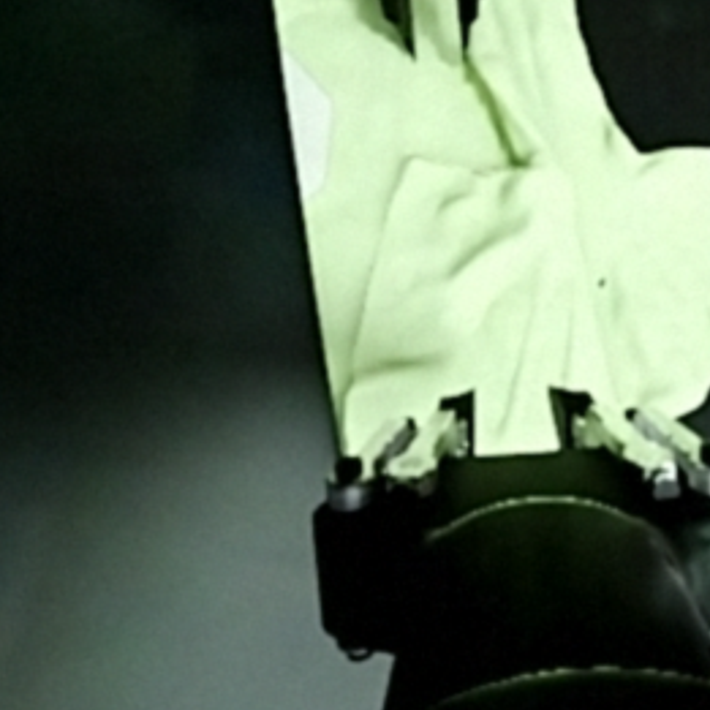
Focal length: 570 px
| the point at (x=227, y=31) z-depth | 314 mm |
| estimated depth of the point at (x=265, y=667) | 296 mm |
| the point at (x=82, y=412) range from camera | 291 mm |
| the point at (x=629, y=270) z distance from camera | 343 mm |
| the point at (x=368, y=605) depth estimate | 117 mm |
